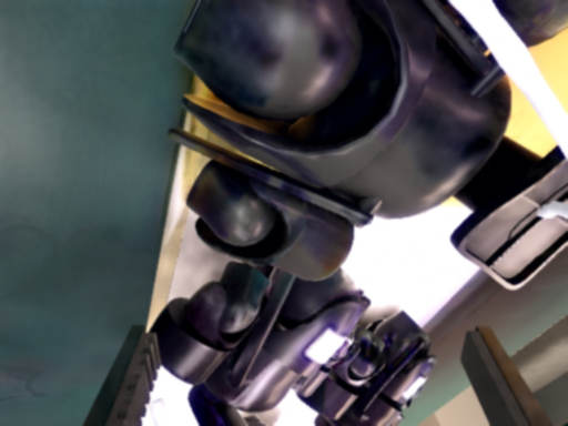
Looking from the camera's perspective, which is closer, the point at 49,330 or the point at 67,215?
the point at 67,215

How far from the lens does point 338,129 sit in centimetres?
23.1

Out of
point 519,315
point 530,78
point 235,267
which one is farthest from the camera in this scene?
point 519,315

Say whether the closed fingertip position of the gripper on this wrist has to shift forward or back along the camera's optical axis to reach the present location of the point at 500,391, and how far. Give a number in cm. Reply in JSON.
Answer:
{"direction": "back", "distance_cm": 2.2}

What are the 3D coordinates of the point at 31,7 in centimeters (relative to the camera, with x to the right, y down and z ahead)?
(-12.1, -9.8, 22.1)

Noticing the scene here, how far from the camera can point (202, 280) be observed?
441 millimetres

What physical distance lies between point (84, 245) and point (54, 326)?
11.9 centimetres

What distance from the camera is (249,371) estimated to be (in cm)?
37.7

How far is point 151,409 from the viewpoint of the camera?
0.33 metres

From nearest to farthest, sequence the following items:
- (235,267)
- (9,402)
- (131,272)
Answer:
(235,267)
(131,272)
(9,402)

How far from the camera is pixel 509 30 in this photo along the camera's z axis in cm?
12.0

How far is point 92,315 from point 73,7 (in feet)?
0.95

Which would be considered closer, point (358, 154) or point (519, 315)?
point (358, 154)

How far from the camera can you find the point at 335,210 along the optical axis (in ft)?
0.80

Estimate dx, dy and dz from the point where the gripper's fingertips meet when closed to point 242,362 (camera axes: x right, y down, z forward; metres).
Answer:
(-0.041, 0.083, 0.243)

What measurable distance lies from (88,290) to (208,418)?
0.15 metres

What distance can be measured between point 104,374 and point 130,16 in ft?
1.37

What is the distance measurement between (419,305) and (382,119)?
0.51m

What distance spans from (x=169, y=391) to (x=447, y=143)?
1.746 ft

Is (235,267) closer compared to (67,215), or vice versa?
(67,215)

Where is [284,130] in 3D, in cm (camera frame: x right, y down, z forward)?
(0.0, -4.7, 26.4)

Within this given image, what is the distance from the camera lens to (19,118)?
261 millimetres

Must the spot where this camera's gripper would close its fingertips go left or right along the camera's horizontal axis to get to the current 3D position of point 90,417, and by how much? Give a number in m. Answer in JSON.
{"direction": "left", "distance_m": 0.051}

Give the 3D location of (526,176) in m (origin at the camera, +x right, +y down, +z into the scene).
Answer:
(0.105, -0.016, 0.201)

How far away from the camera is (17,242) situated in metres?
0.33

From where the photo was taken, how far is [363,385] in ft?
1.90

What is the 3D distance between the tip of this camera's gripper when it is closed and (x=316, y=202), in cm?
12.1
